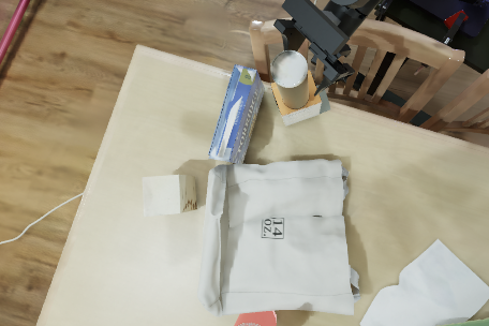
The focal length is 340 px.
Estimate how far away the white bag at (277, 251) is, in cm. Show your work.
Real size ~ 30.2 cm
Edges: (276, 162), (279, 309)
Size in pixels = sqrt((279 - 276)**2 + (309 - 162)**2) = 147 px
Distance = focal length * real size / size in pixels = 340 * 30.2 / 147 = 69.9 cm
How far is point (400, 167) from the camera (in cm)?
79.1
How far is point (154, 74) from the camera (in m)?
0.84
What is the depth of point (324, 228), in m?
0.75
